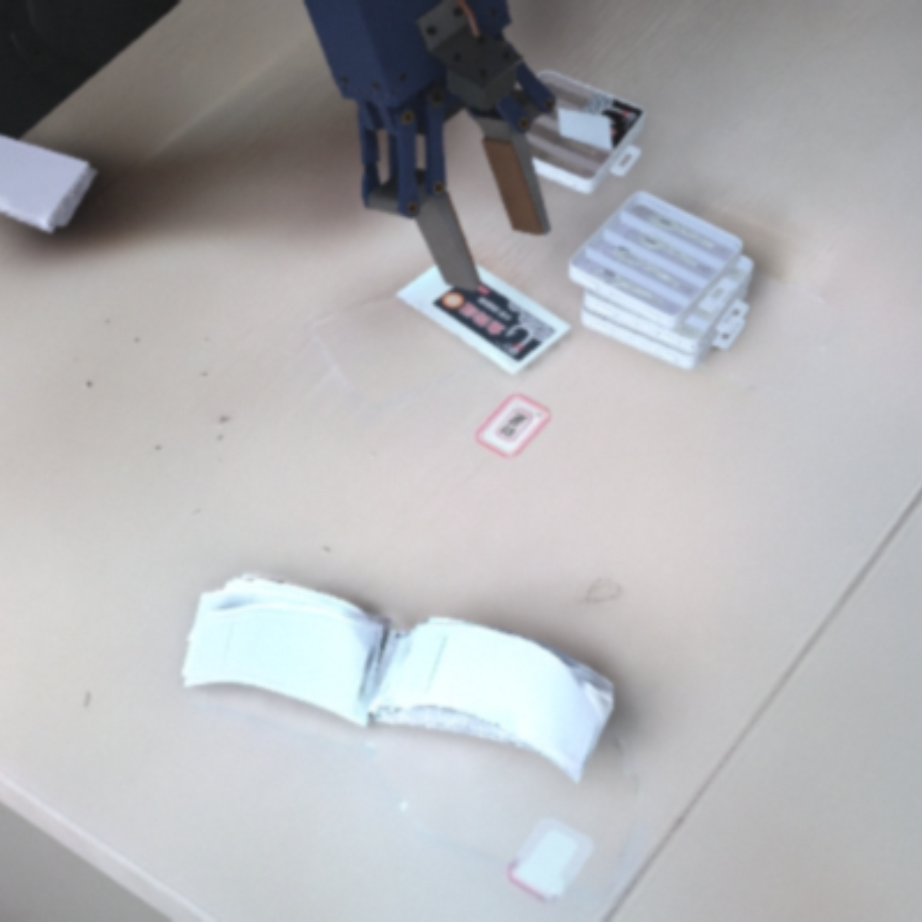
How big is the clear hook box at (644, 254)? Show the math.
Real span ~ 7.5 cm
Edges: (597, 230), (728, 296)
Apparent span = sqrt((728 - 597)**2 + (296 - 230)**2) = 147 px
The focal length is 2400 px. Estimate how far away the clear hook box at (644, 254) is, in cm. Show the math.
Depth = focal length * real span / apparent span = 2400 * 7.5 / 147 = 122.4 cm
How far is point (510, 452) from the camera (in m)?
1.18
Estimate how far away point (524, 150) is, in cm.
117.4
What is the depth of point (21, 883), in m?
1.22
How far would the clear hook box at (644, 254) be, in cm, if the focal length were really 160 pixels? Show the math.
Depth = focal length * real span / apparent span = 160 * 7.5 / 147 = 8.2 cm
